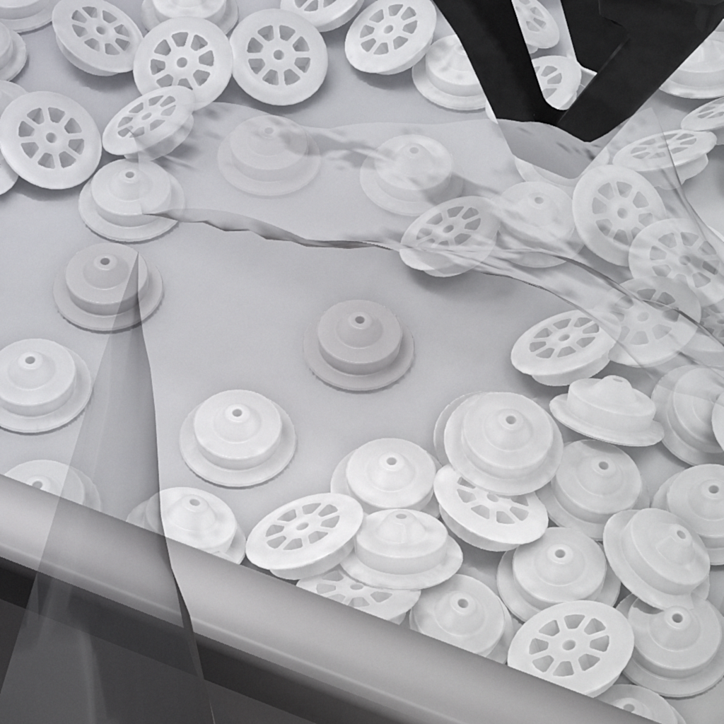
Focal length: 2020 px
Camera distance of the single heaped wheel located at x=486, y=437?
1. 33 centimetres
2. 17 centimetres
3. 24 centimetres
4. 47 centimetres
4

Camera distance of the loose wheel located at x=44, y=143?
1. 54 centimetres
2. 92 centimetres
1

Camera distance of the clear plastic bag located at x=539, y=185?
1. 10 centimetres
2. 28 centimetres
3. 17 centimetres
2

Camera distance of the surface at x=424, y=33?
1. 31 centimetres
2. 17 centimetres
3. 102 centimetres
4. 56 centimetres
4

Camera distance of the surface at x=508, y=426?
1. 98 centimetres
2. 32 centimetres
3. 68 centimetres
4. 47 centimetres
4

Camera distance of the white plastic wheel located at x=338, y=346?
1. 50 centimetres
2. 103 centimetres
1

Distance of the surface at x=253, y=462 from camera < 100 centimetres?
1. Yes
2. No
1

